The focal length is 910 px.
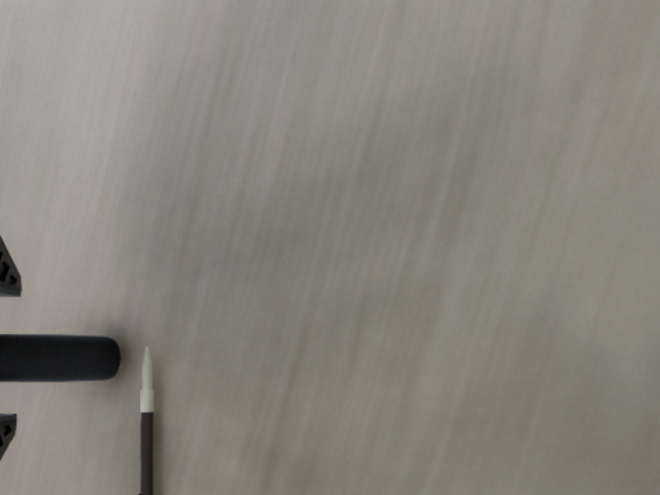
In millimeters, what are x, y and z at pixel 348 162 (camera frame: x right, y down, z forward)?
(4, -17, 181)

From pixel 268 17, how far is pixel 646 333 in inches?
4.23

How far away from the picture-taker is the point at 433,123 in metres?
0.168

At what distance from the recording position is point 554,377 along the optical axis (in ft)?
0.484

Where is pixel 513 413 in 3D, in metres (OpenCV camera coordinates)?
(0.031, 0.028, 0.152)

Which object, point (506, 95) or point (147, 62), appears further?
point (147, 62)

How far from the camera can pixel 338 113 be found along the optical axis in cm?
18.4

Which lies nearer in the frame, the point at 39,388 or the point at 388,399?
the point at 388,399

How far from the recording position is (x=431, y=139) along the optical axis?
6.62 inches

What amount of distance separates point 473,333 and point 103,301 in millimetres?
108

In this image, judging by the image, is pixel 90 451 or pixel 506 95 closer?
pixel 506 95

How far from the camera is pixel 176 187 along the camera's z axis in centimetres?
21.4

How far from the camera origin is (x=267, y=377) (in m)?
0.189

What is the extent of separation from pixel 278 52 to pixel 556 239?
79 millimetres

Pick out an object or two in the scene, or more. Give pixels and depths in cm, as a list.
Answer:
- black grip sleeve (36, 349): 20.4 cm
- dark brown thin rod (145, 473): 20.7 cm

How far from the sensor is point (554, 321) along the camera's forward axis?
0.488 ft

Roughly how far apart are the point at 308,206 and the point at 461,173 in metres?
0.037

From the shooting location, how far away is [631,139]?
0.143m
